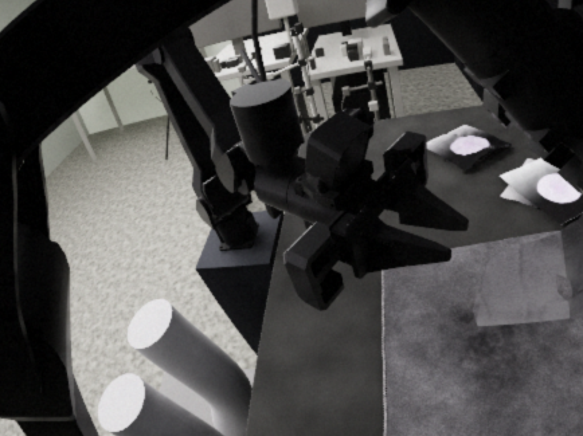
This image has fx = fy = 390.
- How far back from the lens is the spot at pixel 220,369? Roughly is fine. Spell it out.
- Sixty-seven centimetres
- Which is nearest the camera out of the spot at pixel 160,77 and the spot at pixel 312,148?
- The spot at pixel 312,148
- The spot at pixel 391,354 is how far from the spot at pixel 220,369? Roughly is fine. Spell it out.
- Thirty-six centimetres
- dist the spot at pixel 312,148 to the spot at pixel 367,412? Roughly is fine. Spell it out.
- Thirty centimetres
